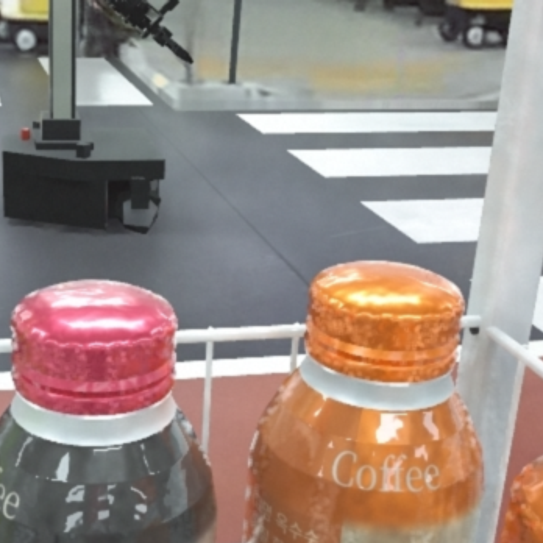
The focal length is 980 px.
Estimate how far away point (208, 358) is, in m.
0.292
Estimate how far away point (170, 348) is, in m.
0.221
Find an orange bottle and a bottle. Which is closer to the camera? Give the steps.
Orange bottle: at (386, 408), depth ≈ 23.6 cm
Bottle: at (94, 379), depth ≈ 21.1 cm
Comparison: 21.1 < 23.6
Closer: bottle
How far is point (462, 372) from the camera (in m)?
0.315
